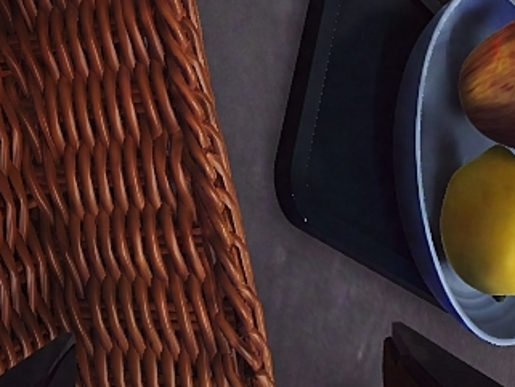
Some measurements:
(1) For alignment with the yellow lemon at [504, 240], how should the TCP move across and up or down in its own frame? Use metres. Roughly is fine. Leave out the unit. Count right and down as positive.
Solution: 0.14, 0.10
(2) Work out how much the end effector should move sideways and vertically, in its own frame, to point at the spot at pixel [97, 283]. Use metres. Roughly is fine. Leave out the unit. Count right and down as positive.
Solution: -0.04, 0.05
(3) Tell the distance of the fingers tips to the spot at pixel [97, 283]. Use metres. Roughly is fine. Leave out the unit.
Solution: 0.14
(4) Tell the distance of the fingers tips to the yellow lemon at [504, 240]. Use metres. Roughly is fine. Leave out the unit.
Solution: 0.33
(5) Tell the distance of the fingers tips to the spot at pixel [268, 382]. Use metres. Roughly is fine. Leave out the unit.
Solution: 0.14
